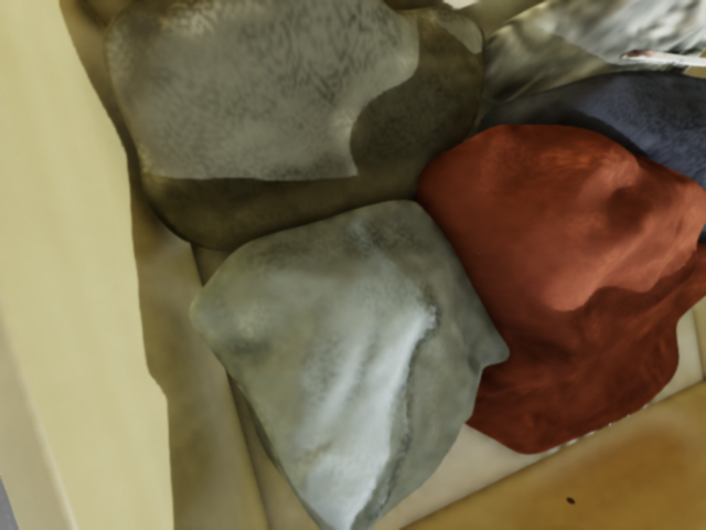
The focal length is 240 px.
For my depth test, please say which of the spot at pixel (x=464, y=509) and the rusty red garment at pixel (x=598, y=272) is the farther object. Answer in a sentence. I'd go with the spot at pixel (x=464, y=509).
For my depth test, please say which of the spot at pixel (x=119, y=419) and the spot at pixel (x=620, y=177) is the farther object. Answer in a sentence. I'd go with the spot at pixel (x=620, y=177).
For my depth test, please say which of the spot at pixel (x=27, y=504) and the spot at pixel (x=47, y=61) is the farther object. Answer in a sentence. I'd go with the spot at pixel (x=47, y=61).
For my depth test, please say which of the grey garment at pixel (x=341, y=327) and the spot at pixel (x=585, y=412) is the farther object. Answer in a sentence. I'd go with the spot at pixel (x=585, y=412).
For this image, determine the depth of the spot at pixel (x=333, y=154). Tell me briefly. 0.182 meters, roughly.
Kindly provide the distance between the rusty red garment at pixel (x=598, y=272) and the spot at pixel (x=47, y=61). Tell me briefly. roughly 0.306 meters
